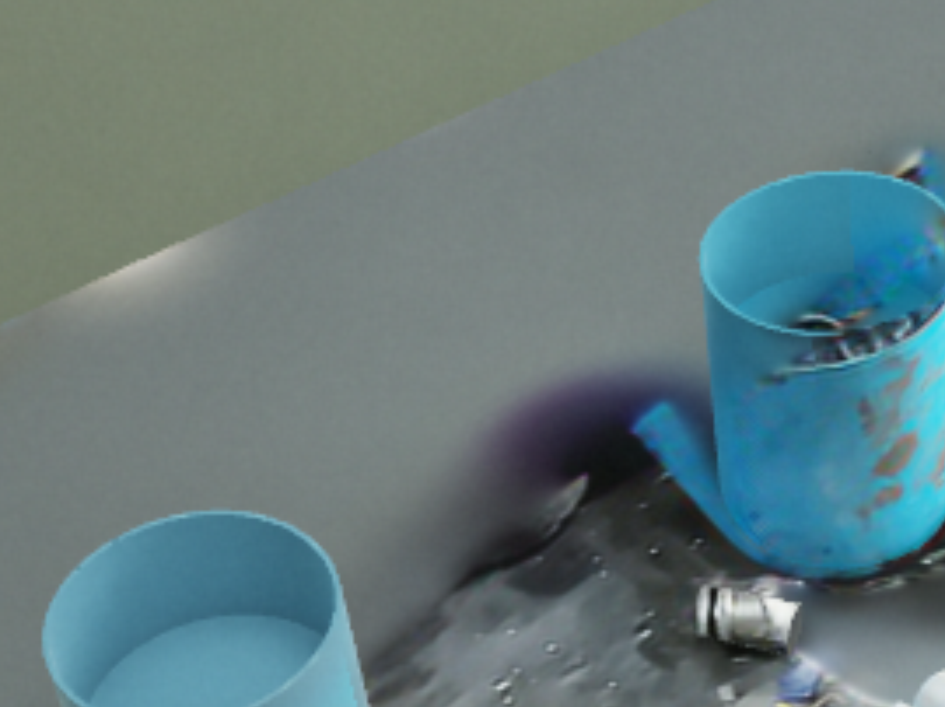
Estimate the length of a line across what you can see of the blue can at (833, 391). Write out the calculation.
Actual size ≈ 15.8 cm
Edge pixels: (833, 172), (833, 566)
Apparent size = 566 − 172 = 394 px
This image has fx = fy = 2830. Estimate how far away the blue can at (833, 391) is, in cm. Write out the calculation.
Depth = focal length × actual size / apparent size = 2830 × 15.8 / 394 = 113.5 cm
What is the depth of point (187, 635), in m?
1.04
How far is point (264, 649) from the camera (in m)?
1.04
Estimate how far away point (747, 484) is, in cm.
113.7
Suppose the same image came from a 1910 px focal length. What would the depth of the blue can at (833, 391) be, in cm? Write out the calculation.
Depth = focal length × actual size / apparent size = 1910 × 15.8 / 394 = 76.6 cm
